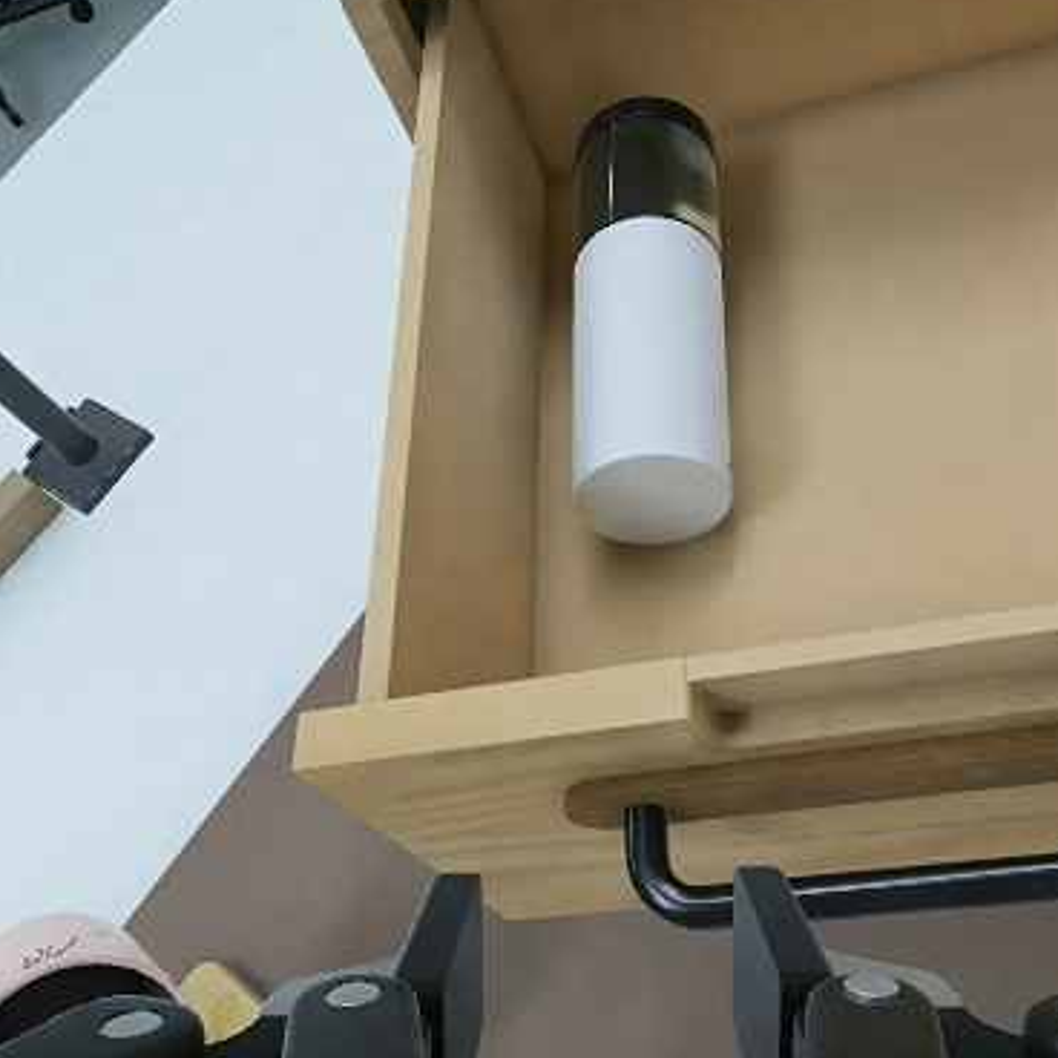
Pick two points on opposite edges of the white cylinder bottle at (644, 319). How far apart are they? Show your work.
True span: about 5.6 cm
Opposite edges: (575, 319), (724, 319)
Span in pixels = 724 - 575 = 149 px
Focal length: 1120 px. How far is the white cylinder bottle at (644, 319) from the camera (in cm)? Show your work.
Distance = focal length * true span / span in pixels = 1120 * 5.6 / 149 = 42.1 cm
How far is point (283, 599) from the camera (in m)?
0.72
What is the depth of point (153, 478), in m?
0.81
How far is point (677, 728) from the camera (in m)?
0.25
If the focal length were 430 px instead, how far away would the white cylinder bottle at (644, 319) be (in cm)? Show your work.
Distance = focal length * true span / span in pixels = 430 * 5.6 / 149 = 16.2 cm
